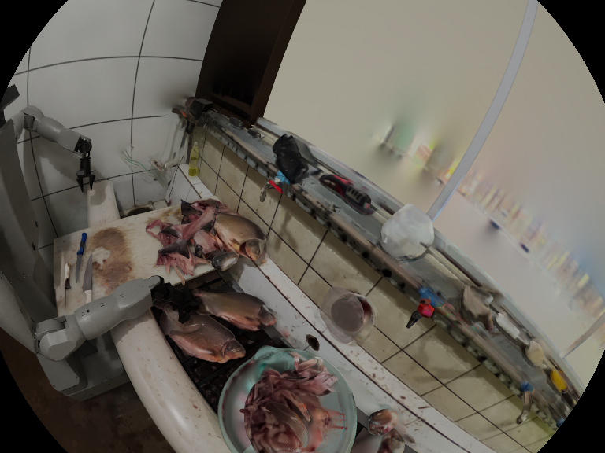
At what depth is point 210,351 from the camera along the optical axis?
2.265 ft

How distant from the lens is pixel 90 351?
2.404ft

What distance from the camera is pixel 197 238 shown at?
0.887m

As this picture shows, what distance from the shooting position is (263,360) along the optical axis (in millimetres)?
646

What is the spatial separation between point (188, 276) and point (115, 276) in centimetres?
31.9

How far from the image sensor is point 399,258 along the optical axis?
0.557 metres

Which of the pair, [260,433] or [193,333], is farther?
[193,333]

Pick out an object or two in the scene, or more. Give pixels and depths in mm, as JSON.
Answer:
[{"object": "whole fish", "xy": [225, 305], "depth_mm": 857}, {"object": "fish remains", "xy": [209, 209], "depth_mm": 1092}]

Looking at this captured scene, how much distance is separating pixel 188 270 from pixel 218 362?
1.226 feet

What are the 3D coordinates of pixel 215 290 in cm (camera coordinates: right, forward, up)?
(-39.2, 93.4, -28.9)

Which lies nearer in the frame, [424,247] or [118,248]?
[424,247]

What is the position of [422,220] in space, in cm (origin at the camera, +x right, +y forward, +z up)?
(32.2, 54.5, 1.6)

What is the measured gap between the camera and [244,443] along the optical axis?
1.472ft

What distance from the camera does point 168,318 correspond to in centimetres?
73.3

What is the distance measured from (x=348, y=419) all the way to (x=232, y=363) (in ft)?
1.529

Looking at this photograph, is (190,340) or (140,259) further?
(140,259)

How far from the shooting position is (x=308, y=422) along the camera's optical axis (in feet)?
1.566

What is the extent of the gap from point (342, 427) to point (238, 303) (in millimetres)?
636
